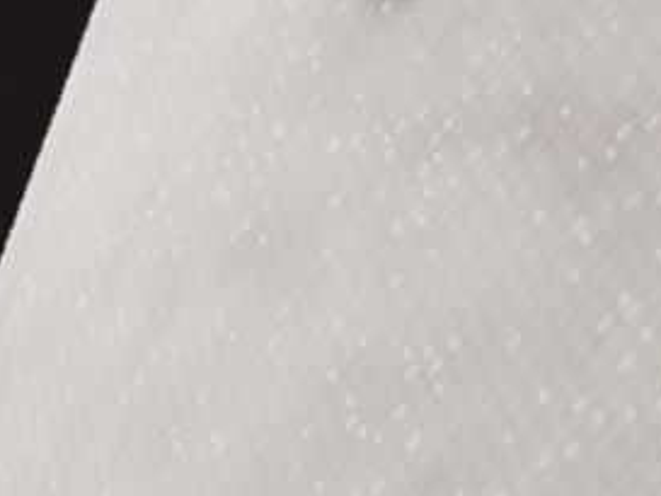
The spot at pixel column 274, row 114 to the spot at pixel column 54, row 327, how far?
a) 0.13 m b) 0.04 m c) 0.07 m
a
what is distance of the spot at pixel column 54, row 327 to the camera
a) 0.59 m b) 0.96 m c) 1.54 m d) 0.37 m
b
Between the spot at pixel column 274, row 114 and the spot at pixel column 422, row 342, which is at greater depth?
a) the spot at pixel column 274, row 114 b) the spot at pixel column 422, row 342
a
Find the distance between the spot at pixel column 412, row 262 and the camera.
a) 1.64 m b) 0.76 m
b
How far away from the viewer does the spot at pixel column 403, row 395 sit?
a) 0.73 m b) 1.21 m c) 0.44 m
a
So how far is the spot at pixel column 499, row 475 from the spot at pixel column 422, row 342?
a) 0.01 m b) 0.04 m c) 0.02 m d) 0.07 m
d
